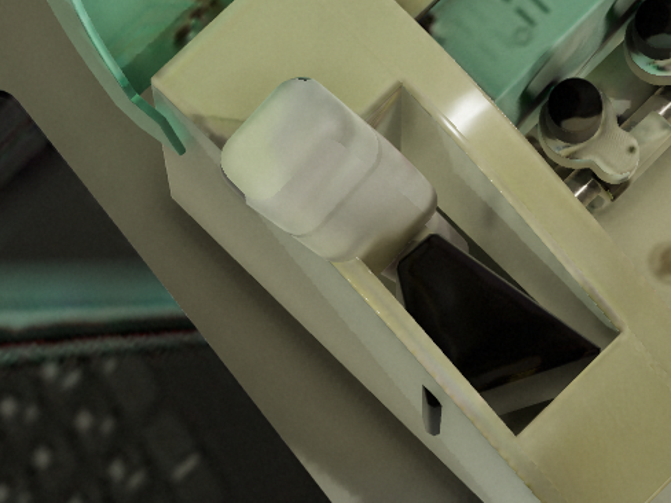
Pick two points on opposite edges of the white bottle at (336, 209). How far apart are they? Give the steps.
Physical size ≈ 3.8 cm
Endpoints: (306, 245), (391, 144)
Size in pixels = sqrt((391 - 306)^2 + (245 - 144)^2) = 132 px
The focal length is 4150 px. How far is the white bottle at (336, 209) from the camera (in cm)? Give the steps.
Depth = focal length * physical size / size in pixels = 4150 * 3.8 / 132 = 119.5 cm
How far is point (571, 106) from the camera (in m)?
1.279
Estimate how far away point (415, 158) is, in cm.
128.8
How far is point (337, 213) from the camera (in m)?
1.189
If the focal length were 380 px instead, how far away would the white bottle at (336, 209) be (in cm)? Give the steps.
Depth = focal length * physical size / size in pixels = 380 * 3.8 / 132 = 10.9 cm
